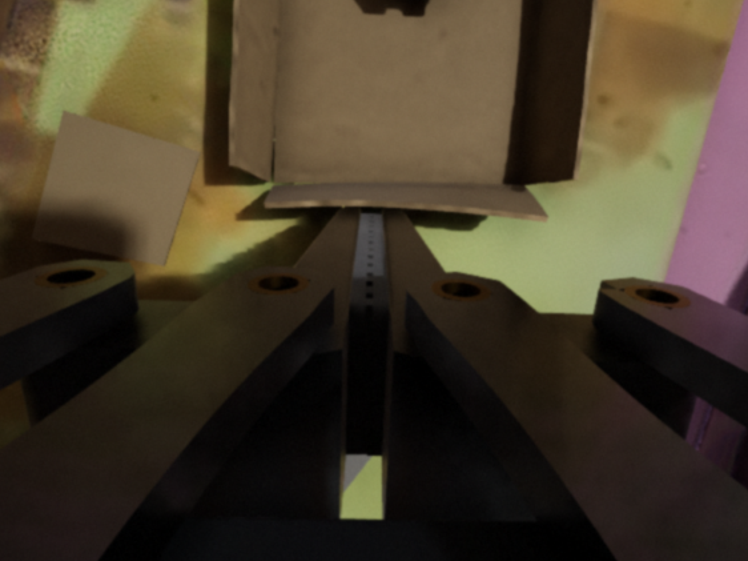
width of the small brown cardboard scrap in scene: 3.5 cm
